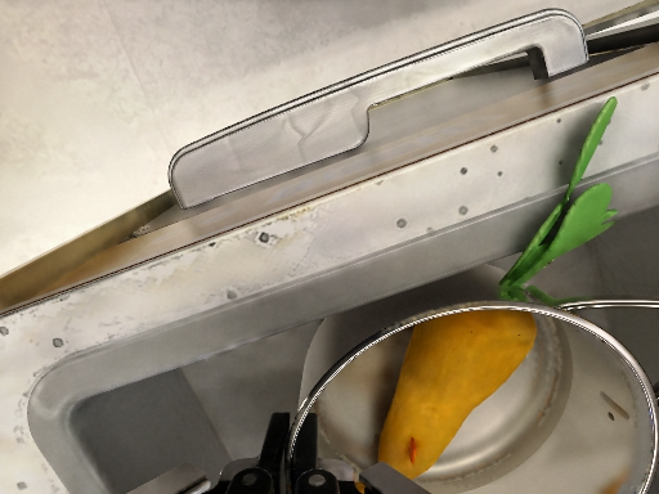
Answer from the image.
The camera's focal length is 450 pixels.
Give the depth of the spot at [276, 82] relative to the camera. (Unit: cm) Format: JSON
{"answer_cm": 66.0}
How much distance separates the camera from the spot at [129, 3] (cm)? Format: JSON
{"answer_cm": 62.9}
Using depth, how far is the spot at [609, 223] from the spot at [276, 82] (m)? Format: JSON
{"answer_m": 0.594}
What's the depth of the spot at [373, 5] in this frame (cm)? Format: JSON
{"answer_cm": 62.8}
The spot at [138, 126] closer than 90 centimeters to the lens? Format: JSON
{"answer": true}
